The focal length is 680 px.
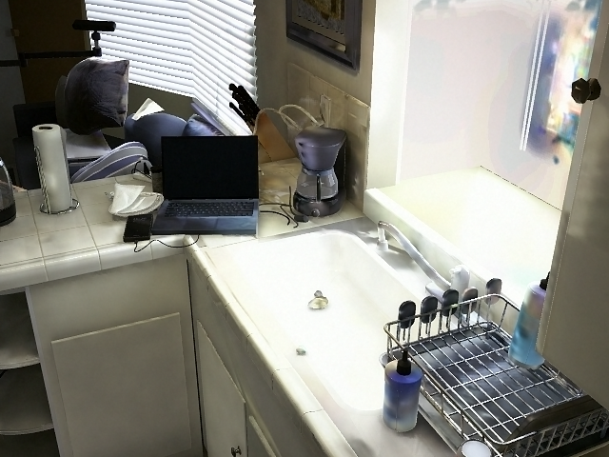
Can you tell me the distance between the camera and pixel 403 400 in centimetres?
133.3

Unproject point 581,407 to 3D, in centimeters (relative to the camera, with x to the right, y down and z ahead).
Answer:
(50.7, 32.8, 124.6)

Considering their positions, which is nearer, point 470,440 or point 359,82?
point 470,440

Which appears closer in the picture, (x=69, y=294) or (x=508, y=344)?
(x=508, y=344)

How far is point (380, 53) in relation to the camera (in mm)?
2042

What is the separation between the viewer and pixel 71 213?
2254 mm

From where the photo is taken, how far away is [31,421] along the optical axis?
2.213m

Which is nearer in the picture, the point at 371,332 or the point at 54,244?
the point at 371,332

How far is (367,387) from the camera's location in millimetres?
1695

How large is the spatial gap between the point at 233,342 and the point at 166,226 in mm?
495

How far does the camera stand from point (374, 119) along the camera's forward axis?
213.2 cm

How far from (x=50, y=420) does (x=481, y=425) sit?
1470 millimetres

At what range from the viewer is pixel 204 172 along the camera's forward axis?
2.298 metres

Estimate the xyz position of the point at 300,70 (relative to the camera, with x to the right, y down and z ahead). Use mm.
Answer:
(-16, -585, 2530)

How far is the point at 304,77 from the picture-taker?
8.208 ft

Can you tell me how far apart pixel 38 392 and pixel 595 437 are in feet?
5.882

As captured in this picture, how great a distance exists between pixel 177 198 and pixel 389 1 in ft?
3.073

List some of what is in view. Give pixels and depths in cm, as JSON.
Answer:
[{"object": "white paper towel roll", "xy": [52, 162], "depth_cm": 217.2}, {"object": "black laptop", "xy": [225, 191], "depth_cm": 230.5}, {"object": "dish rack", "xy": [461, 372], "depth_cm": 145.5}, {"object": "coffee pot", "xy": [325, 184], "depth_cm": 220.7}, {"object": "coffee maker", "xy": [322, 153], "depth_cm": 214.9}]
